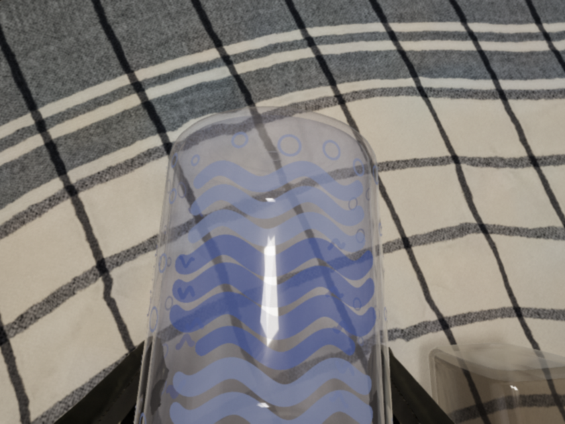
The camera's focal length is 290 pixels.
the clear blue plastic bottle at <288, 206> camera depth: 6.3 cm.
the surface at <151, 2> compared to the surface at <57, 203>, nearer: The surface at <57, 203>.
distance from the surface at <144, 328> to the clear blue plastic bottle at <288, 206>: 14.4 cm.
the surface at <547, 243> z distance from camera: 20.0 cm.
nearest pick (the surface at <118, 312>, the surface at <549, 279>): The surface at <118, 312>.
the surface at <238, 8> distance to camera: 20.4 cm.
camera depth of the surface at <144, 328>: 16.1 cm.
